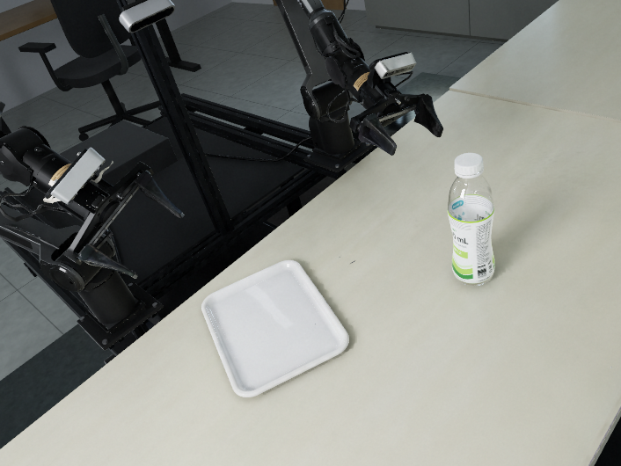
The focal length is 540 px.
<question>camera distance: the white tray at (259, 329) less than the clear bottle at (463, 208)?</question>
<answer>no</answer>
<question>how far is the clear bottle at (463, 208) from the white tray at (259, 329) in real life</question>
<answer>0.39m</answer>
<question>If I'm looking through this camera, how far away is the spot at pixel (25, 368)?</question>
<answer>2.08m</answer>
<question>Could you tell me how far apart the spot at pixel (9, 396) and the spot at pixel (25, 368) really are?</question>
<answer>0.12m</answer>
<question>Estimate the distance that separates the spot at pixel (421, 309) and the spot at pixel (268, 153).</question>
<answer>0.70m</answer>
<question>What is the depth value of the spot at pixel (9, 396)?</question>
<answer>1.98m</answer>
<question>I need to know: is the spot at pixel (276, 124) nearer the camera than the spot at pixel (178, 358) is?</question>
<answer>no</answer>
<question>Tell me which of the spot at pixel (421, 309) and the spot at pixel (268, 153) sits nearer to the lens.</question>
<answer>the spot at pixel (421, 309)</answer>
